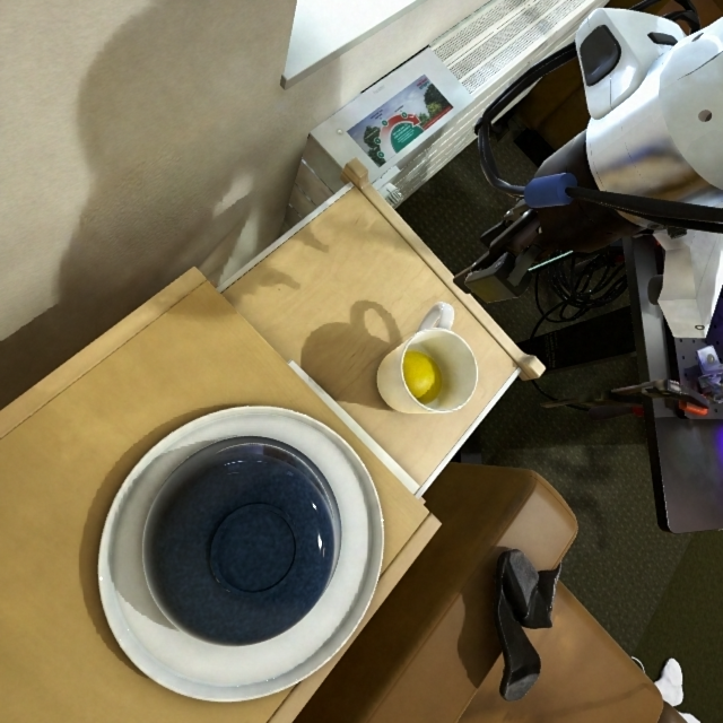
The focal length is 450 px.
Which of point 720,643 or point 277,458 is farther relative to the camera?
point 720,643

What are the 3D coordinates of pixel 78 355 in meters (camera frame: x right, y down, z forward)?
(-0.267, -0.006, 0.427)

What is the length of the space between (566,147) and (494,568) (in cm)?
47.6

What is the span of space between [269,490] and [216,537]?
0.055 meters

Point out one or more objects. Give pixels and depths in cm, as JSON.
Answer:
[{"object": "dark blue bowl", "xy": [255, 573], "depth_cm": 37.7}, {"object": "white mug", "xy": [445, 354], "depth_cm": 53.1}]

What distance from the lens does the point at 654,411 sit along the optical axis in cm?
63.9

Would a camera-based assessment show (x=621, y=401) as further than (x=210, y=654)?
Yes

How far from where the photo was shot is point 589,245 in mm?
311

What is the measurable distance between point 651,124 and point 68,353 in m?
0.729

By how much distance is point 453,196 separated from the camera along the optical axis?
1.496 m

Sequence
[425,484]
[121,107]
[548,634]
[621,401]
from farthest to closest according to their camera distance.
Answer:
1. [548,634]
2. [621,401]
3. [425,484]
4. [121,107]

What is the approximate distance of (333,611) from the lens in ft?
1.490

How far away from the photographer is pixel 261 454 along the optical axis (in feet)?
1.361

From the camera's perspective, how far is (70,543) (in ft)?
1.317

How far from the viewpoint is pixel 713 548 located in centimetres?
160.6

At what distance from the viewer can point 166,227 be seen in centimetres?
58.6

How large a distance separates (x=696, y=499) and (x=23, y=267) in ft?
2.841

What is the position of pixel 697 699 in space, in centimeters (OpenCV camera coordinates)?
(109.7, 110.5, 147.8)
